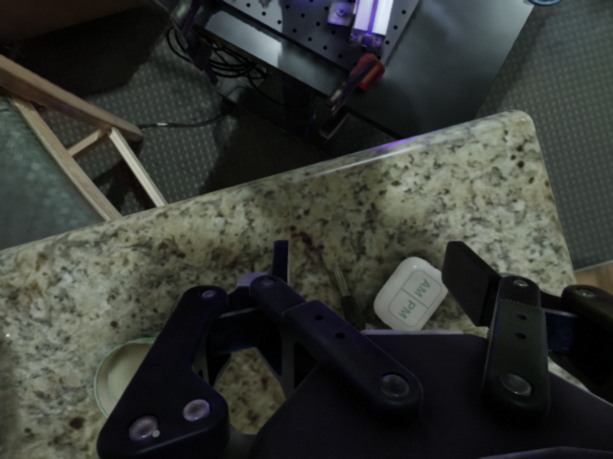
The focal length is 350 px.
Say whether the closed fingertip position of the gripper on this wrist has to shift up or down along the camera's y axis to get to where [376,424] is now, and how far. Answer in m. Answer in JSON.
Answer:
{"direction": "down", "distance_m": 0.027}

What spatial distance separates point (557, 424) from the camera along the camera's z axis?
69 mm

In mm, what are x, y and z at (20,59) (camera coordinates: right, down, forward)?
(-1024, -609, 1237)

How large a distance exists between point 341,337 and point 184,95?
134.7 centimetres

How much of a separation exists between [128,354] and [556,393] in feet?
0.990

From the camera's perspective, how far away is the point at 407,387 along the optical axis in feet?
0.229

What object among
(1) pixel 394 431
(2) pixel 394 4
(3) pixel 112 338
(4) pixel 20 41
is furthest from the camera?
(4) pixel 20 41

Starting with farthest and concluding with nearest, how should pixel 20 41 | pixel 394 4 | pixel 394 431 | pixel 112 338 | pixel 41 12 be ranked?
pixel 20 41 → pixel 41 12 → pixel 394 4 → pixel 112 338 → pixel 394 431

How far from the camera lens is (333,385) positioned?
7.9 cm

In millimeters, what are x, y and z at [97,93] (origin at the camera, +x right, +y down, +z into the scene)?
(-753, -491, 1243)

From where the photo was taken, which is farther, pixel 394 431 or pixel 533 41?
pixel 533 41

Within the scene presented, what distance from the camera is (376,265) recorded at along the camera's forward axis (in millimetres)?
294

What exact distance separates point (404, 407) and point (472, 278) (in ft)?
0.286

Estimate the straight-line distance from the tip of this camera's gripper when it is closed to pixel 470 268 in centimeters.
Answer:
5.0

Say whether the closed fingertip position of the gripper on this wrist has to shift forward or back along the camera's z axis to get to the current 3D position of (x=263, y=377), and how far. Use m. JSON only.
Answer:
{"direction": "forward", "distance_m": 0.122}

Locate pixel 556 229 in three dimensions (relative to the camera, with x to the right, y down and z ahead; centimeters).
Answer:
(21.5, 0.0, 29.7)

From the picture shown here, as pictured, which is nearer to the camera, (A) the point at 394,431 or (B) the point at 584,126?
(A) the point at 394,431

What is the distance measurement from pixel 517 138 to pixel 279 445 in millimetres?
318

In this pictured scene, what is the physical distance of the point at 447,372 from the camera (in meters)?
0.082

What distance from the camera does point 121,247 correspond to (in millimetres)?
290

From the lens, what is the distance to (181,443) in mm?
64

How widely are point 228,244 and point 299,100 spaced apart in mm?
653

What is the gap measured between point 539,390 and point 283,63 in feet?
1.754

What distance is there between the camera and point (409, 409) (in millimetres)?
67

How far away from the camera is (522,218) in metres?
0.296

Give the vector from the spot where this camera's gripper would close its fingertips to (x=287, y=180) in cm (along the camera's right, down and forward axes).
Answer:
(-4.4, -5.4, 12.2)
